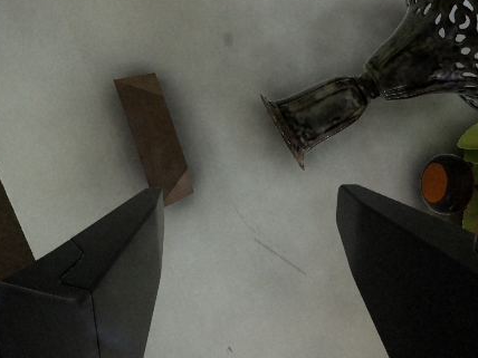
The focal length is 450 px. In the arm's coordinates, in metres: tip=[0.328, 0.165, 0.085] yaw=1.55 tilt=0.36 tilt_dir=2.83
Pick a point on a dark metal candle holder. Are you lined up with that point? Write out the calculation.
Dark metal candle holder: pixel (430, 66)
Spot straight below the gripper: (201, 169)
Offset right in the picture ≈ 0.088 m
Offset up in the picture ≈ 0.044 m
Picture right, in the arm's axes = (cos(yaw), sin(yaw)) = (cos(1.55), sin(1.55)) = (0.021, 1.000)
Picture up, in the arm's axes = (-sin(yaw), cos(yaw)) = (-1.000, 0.021)
Move = offset right × picture right + offset up × picture up = 0.088 × (0.021, 1.000) + 0.044 × (-1.000, 0.021) = (-0.042, 0.089) m
Target = tip + move = (0.328, 0.165) + (-0.042, 0.089) = (0.286, 0.254) m
Distance to move = √((-0.042)² + 0.089²) = 0.098 m
Lined up (within 0.02 m)? 0.098 ≥ 0.02, so no
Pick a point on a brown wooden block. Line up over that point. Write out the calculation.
Brown wooden block: pixel (159, 137)
Spot straight below the gripper: (201, 169)
Offset right in the picture ≈ -0.021 m
Offset up in the picture ≈ 0.017 m
Picture right, in the arm's axes = (cos(yaw), sin(yaw)) = (cos(1.55), sin(1.55)) = (0.021, 1.000)
Picture up, in the arm's axes = (-sin(yaw), cos(yaw)) = (-1.000, 0.021)
Move = offset right × picture right + offset up × picture up = -0.021 × (0.021, 1.000) + 0.017 × (-1.000, 0.021) = (-0.017, -0.021) m
Target = tip + move = (0.328, 0.165) + (-0.017, -0.021) = (0.311, 0.144) m
Distance to move = √((-0.017)² + (-0.021)²) = 0.027 m
Lined up to begin with (within 0.02 m)? 0.027 ≥ 0.02, so no
